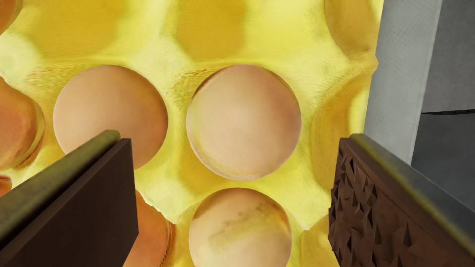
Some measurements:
1. What's the along-axis gap between the gripper tips and the brown egg located at <252, 257>? (Unit: cm)
Around 3.7 centimeters.
2. Along the tool's pointing axis, how far past the tip is pixel <262, 119>? (Unit: cm)
Around 3.7 centimeters.
3. Must the end effector translate rightward to align with pixel <286, 214>?
Yes.
